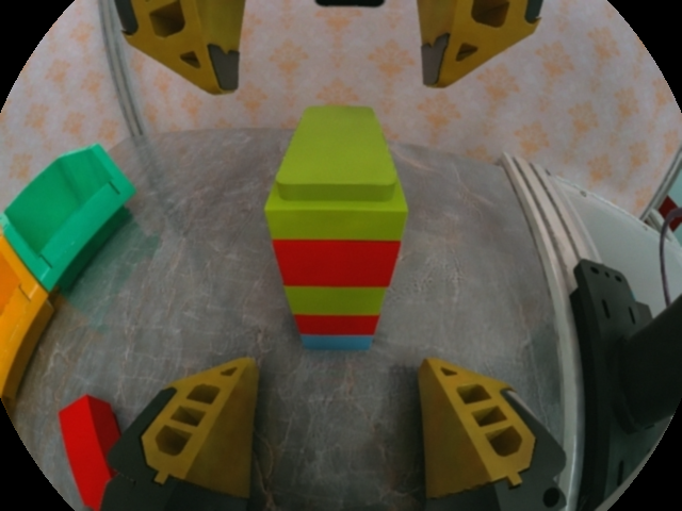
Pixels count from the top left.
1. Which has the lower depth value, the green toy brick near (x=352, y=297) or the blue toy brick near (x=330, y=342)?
The green toy brick, I think.
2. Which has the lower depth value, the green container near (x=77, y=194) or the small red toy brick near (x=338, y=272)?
The small red toy brick, I think.
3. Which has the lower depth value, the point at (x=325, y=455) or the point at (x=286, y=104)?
The point at (x=325, y=455), I think.
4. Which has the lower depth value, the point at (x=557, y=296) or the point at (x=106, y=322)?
The point at (x=106, y=322), I think.
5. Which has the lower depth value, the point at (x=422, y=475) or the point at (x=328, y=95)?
The point at (x=422, y=475), I think.
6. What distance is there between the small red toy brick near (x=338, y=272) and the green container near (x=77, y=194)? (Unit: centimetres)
About 37.9 cm.
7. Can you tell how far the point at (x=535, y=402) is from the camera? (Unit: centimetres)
9.2 cm.
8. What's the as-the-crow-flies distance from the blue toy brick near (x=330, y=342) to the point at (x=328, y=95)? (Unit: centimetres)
Roughly 33.5 cm.
